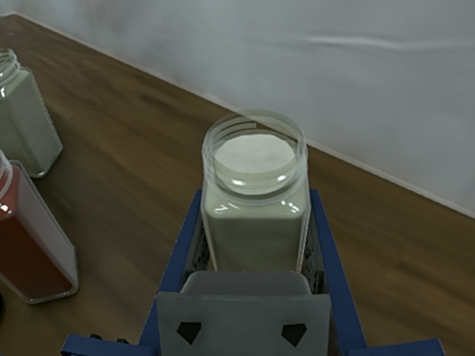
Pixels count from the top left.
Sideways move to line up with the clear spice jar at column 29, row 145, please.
Probably 17.4 centimeters left.
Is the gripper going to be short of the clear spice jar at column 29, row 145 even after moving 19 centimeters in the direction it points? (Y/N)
N
